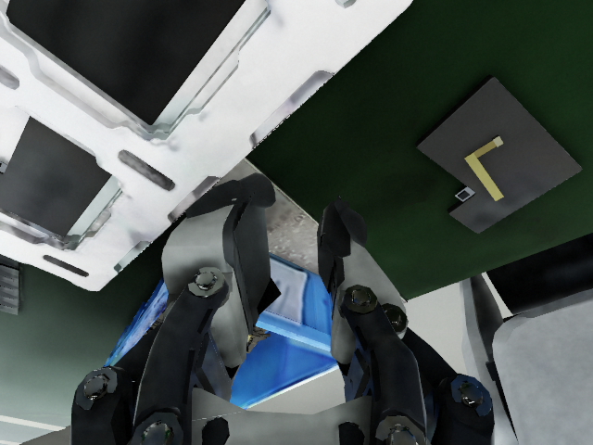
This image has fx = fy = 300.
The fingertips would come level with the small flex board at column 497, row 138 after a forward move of 4.1 centimeters.
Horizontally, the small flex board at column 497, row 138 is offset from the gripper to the right.
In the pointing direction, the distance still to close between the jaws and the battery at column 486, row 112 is 4.3 centimeters.
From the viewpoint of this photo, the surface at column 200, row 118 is 13.5 centimeters away.
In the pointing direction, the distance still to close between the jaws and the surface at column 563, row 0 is 4.8 centimeters.
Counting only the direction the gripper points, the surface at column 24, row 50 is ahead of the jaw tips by 3.5 centimeters.
